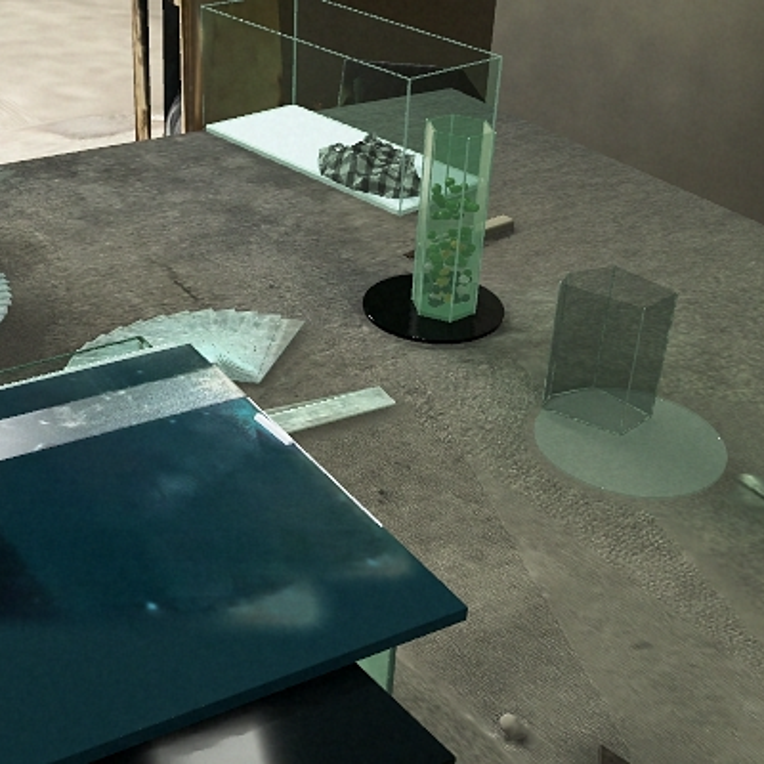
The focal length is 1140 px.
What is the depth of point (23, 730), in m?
0.562
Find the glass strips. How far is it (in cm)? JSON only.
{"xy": [302, 421], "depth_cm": 116.2}
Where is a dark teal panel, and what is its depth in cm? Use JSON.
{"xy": [119, 629], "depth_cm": 62.6}
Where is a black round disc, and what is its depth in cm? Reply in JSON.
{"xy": [388, 300], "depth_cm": 140.6}
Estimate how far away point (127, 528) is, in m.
0.700
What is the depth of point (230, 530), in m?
0.706
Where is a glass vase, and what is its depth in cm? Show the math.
Location: (445, 170)
Edges: (439, 318), (462, 116)
Size in pixels = sqrt((462 - 439)^2 + (318 - 116)^2) = 203 px
True size ≈ 23.8 cm
Distance from the camera = focal length * true size / size in pixels = 1140 * 23.8 / 203 = 133.7 cm
